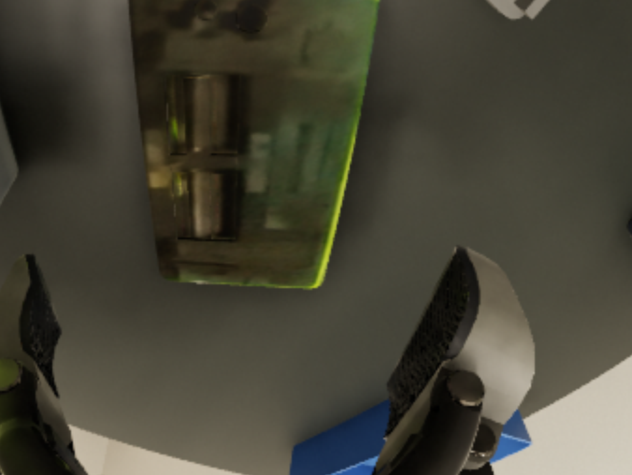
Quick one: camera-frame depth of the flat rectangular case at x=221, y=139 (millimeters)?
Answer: That's 160 mm.
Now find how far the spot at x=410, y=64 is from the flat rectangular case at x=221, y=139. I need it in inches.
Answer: Straight line: 3.0 in.
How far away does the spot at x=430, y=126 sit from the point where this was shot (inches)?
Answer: That's 7.0 in.
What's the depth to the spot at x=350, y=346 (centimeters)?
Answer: Roughly 28.1 cm.
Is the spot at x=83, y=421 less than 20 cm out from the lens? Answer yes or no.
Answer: no
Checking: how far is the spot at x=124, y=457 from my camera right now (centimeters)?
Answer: About 146.0 cm.
